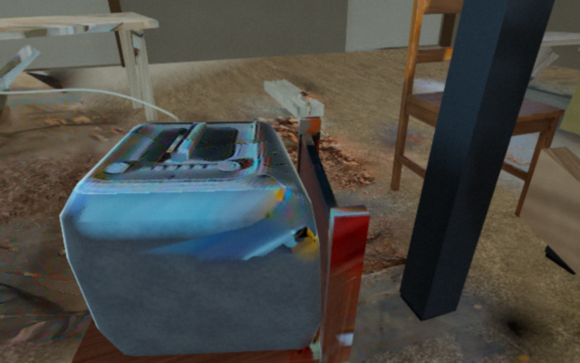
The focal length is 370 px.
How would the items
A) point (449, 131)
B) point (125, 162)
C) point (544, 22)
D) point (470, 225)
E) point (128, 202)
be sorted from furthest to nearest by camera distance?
point (470, 225)
point (449, 131)
point (544, 22)
point (125, 162)
point (128, 202)

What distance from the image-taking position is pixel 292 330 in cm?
53.4

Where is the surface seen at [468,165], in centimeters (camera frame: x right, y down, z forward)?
(39.6, -3.5, 82.2)

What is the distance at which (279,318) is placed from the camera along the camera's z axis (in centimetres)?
52.1

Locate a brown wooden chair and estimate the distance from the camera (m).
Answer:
(423, 110), 1.421 m

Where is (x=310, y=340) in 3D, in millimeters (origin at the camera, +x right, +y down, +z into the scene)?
(31, 242, 562)

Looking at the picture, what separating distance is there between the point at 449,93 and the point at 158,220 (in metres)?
0.695

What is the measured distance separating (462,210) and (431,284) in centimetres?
22.1

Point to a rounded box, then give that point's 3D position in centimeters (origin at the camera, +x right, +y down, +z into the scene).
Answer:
(219, 250), at (-8.8, 8.6, 46.4)

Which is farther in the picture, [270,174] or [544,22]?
[544,22]

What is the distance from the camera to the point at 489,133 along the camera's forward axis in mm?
802

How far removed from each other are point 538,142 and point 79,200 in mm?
1504

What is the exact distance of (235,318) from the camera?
1.700ft

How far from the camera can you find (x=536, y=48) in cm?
74.3

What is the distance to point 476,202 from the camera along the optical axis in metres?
0.885

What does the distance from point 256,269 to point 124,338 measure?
0.758ft

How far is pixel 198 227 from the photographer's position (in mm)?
452

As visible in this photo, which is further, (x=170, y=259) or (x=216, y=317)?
(x=216, y=317)

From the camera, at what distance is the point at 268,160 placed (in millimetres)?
516
